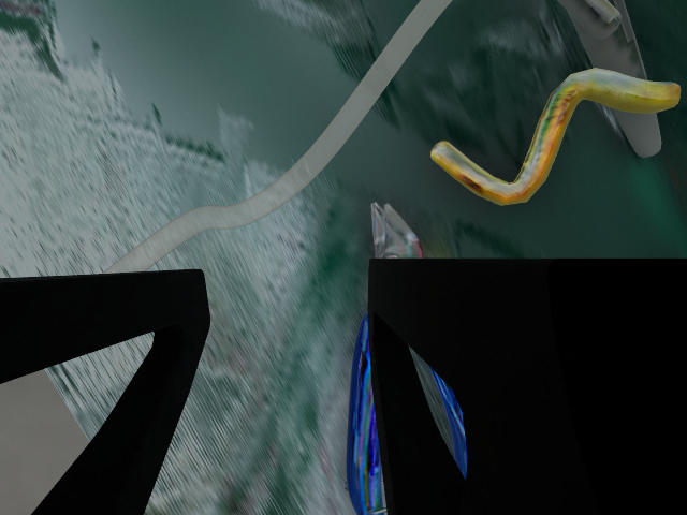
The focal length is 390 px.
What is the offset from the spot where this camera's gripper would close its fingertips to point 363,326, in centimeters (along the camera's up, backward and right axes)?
(-1.9, -6.1, 2.0)

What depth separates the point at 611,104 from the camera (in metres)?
0.118

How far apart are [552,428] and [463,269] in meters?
0.011

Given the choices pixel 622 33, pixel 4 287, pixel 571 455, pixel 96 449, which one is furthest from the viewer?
pixel 622 33

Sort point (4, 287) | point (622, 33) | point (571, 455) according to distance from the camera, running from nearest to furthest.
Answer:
point (571, 455) → point (4, 287) → point (622, 33)

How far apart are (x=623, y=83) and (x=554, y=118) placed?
0.062ft

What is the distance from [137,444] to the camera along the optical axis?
61 mm

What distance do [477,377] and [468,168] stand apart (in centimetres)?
12.2

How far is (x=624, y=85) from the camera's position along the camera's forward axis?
4.43 inches

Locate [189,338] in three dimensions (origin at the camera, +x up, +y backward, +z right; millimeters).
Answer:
(-16, -78, -31)

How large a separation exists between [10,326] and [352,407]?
0.131 meters

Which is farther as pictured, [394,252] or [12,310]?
[394,252]

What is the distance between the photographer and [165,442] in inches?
2.72

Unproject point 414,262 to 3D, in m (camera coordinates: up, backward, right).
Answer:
(0.000, -0.039, 0.007)

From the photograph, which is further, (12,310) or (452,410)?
(452,410)

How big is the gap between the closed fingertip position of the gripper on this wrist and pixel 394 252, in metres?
0.065

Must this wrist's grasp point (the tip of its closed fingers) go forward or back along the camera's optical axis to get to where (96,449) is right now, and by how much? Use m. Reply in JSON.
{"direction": "back", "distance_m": 0.027}

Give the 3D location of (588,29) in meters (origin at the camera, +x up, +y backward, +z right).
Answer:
(0.070, -0.118, 0.075)

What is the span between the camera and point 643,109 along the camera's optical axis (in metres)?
0.116

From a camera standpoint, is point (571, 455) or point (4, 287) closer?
point (571, 455)

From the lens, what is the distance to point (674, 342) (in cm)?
2.8

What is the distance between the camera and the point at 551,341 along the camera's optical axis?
0.052 ft

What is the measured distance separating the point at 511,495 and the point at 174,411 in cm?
6.8

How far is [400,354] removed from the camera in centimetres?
7.0

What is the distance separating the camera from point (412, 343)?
0.040 m

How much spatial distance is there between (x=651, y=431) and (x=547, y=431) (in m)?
0.017

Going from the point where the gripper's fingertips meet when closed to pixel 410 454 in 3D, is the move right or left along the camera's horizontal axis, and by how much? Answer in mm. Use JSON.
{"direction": "right", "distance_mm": 23}
